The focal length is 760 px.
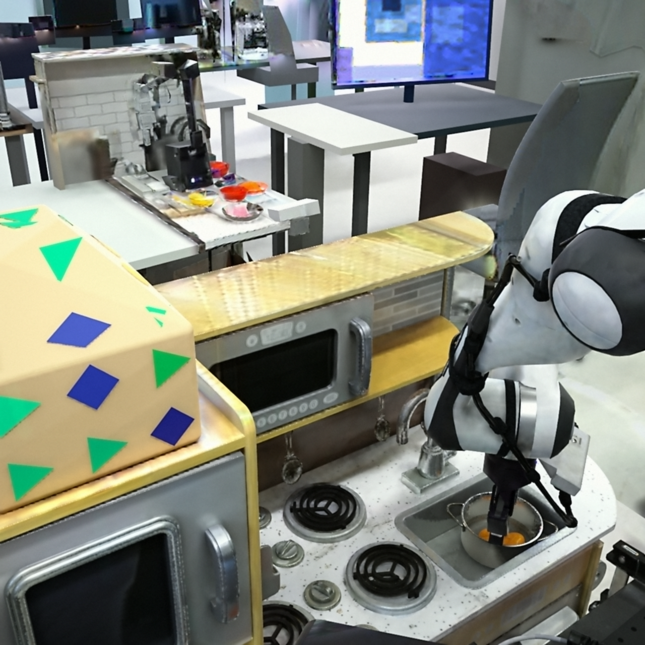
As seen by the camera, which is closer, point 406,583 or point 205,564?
point 205,564

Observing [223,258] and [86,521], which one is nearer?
[86,521]

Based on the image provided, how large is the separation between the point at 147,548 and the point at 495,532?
617 mm

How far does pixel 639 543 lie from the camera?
77.91 inches

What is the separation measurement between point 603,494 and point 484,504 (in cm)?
20.1

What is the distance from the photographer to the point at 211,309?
943 millimetres

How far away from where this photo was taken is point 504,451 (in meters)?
0.94

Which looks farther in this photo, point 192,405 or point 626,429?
point 626,429

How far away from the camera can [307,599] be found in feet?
3.51

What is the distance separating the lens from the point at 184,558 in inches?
27.11

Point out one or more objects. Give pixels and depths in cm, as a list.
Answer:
- hanging strainer [295,469]: 122.1 cm
- tap spout [412,403]: 118.8 cm

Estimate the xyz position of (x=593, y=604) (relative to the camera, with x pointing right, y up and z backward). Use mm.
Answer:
(349, -363, -981)

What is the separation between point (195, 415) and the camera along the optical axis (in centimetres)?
65.0

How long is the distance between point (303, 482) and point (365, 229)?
1.83m

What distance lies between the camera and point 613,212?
23.87 inches

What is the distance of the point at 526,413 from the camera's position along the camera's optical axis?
92.3cm

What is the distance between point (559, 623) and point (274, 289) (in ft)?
2.33

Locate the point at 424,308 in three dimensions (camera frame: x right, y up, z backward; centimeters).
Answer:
(17.3, 2.4, -129.8)
